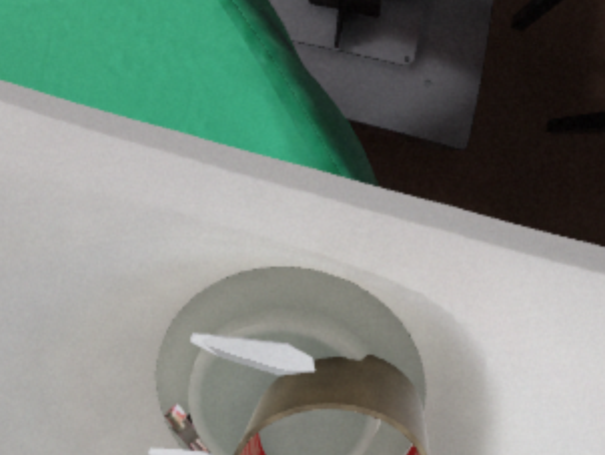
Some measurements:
how far is it the spot at pixel (407, 339) to the spot at pixel (445, 27)
[A] 34.9 cm [B] 66.3 cm
=> B
Order the spot at pixel (451, 209) and the spot at pixel (407, 339) by distance to the camera: which is closest?
[A] the spot at pixel (451, 209) [B] the spot at pixel (407, 339)
=> A
What's the range from the camera to the spot at pixel (29, 285)?
[A] 11.3 cm [B] 23.3 cm
=> A
From where the camera stands, is the spot at pixel (91, 405) or the spot at pixel (445, 27) closer?
[A] the spot at pixel (91, 405) [B] the spot at pixel (445, 27)
=> A
Checking: how far is the spot at pixel (451, 209) from the spot at pixel (29, 285)?
[A] 12.5 cm [B] 23.3 cm
=> A
